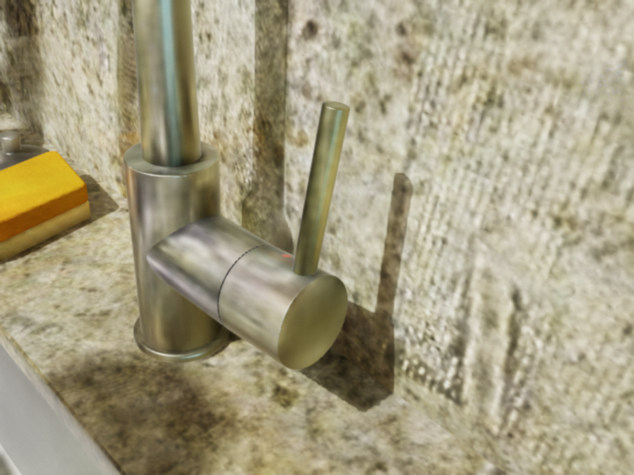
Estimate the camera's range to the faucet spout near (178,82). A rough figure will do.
The faucet spout near (178,82) sits about 0.26 m away.

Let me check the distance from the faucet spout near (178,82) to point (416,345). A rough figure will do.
approx 0.16 m

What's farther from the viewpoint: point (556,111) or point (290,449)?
point (290,449)

